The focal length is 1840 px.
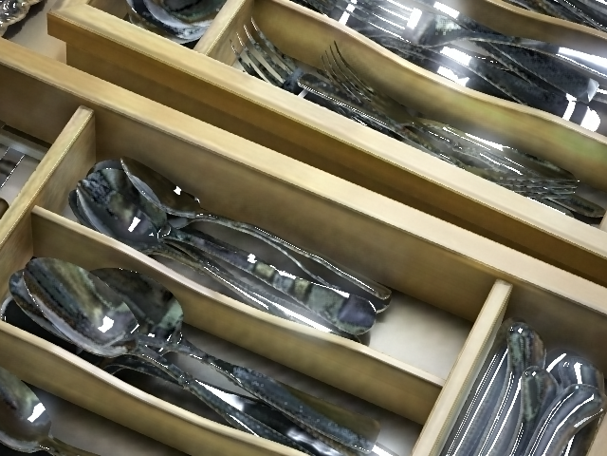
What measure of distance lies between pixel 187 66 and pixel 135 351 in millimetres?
165

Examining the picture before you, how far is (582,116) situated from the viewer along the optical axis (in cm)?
101.9

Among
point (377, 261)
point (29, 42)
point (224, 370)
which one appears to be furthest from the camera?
point (29, 42)

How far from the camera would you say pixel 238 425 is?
0.88 m

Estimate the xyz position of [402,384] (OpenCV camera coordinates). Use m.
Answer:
(0.048, 0.076, 0.895)

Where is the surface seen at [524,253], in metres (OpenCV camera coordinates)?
(0.115, 0.013, 0.960)

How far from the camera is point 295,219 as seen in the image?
3.119ft

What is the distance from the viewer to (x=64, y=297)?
2.946ft

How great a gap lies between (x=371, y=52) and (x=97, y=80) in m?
0.15

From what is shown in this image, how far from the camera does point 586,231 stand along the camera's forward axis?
0.93m

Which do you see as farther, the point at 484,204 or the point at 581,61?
the point at 581,61

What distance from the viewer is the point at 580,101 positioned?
41.07 inches

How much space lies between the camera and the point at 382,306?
0.94 meters

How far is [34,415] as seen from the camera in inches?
34.84

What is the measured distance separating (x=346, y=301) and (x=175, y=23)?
0.604 ft

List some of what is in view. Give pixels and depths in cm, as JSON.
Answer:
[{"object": "spoon", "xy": [72, 306], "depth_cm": 89.9}, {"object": "fork", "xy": [432, 30], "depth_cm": 102.6}]

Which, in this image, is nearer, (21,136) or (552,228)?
(552,228)

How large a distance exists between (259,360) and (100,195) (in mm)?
118
